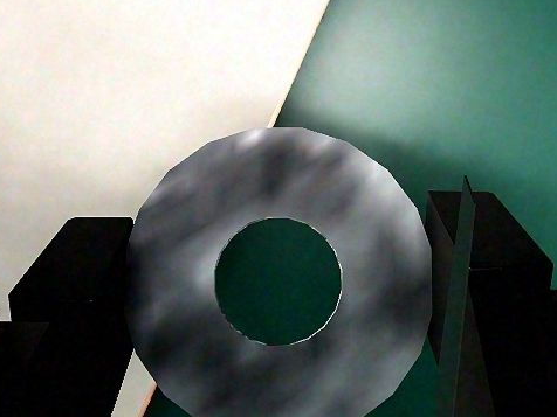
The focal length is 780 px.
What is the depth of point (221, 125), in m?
0.140
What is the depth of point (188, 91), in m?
0.139
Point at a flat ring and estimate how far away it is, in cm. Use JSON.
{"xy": [336, 366], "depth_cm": 8.2}
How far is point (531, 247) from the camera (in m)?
0.072
